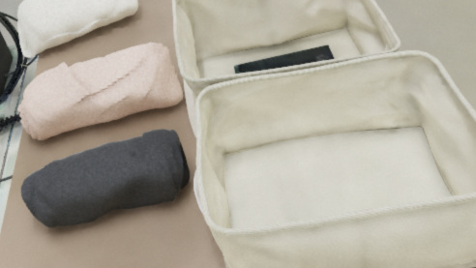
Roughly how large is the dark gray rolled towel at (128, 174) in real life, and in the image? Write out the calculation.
True span ≈ 20.5 cm
Edge pixels: (26, 204), (185, 159)
Span in pixels = √((185 − 26)² + (204 − 159)²) = 165 px
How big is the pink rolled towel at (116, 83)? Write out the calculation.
True span ≈ 23.7 cm
Edge pixels: (18, 110), (175, 68)
Span in pixels = √((175 − 18)² + (110 − 68)²) = 163 px
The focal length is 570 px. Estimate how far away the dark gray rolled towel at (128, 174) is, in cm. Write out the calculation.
Distance from the camera = focal length × true span / span in pixels = 570 × 20.5 / 165 = 70.8 cm
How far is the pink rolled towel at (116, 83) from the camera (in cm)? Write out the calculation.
Distance from the camera = focal length × true span / span in pixels = 570 × 23.7 / 163 = 82.9 cm
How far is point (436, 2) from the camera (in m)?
2.463
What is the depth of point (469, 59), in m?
2.158
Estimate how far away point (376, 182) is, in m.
0.703
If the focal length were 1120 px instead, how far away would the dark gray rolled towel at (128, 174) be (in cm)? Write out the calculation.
Distance from the camera = focal length × true span / span in pixels = 1120 × 20.5 / 165 = 139.2 cm
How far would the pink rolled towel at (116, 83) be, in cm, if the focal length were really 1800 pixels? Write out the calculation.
Distance from the camera = focal length × true span / span in pixels = 1800 × 23.7 / 163 = 261.7 cm
